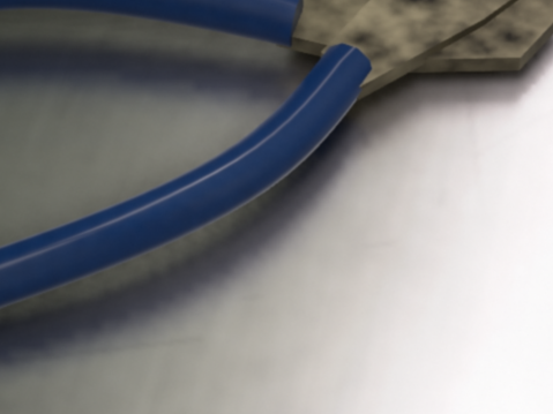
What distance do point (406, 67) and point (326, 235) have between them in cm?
3.7

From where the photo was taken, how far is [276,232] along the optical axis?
1.587 ft

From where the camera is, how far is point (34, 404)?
0.456m

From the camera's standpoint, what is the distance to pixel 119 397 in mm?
457

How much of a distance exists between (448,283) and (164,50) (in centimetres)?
7.5

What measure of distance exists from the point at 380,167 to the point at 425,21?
30 millimetres

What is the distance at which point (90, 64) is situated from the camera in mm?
513

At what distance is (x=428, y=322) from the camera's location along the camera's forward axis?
1.540ft

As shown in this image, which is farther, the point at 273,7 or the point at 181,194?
the point at 273,7

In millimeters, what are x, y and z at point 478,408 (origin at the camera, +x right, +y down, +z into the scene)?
(32, 32, 456)

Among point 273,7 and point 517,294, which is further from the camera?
point 273,7

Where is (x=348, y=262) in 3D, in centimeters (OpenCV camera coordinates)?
(1.2, 0.9, 47.9)

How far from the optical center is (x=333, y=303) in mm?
472

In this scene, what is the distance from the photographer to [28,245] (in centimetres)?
46.3

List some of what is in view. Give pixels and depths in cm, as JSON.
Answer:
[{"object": "blue handled wire cutters", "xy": [424, 35], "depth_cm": 50.6}]

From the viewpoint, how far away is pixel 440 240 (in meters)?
0.483
